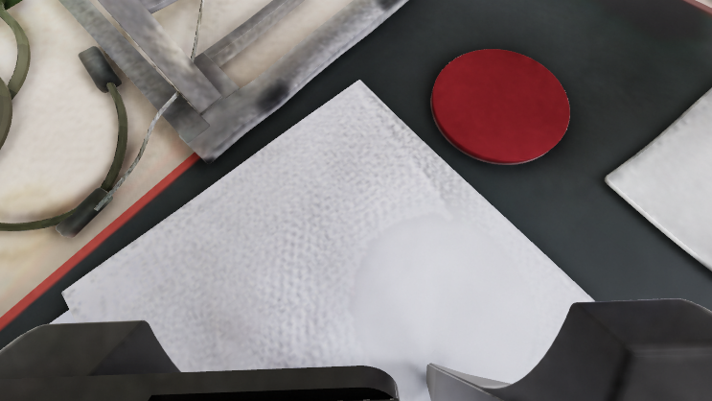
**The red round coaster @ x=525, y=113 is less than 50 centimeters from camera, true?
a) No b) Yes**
b)

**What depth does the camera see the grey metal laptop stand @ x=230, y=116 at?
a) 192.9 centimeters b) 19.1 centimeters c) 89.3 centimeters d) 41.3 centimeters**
b)

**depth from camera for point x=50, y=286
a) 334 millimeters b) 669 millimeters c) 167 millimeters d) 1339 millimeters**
c)

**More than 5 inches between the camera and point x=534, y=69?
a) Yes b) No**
a)

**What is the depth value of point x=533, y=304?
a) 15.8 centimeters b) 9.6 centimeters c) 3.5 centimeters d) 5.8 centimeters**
a)

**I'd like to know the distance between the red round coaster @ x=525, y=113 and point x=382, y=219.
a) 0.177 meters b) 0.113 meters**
b)

